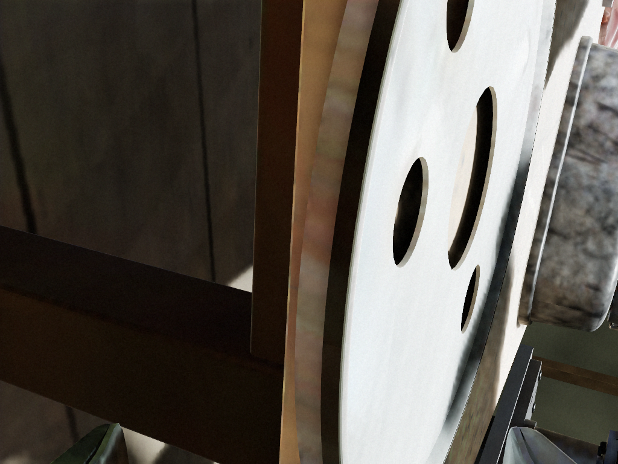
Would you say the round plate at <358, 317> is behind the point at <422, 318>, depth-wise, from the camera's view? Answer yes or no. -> No.
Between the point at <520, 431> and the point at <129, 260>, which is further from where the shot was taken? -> The point at <129, 260>.
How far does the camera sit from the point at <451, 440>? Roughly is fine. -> Approximately 22 centimeters.
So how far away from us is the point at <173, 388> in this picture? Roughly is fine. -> Approximately 27 centimeters.
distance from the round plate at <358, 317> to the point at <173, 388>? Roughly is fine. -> Approximately 17 centimeters.
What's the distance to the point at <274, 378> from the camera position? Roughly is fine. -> Approximately 24 centimeters.
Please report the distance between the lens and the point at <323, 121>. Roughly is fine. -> Approximately 10 centimeters.
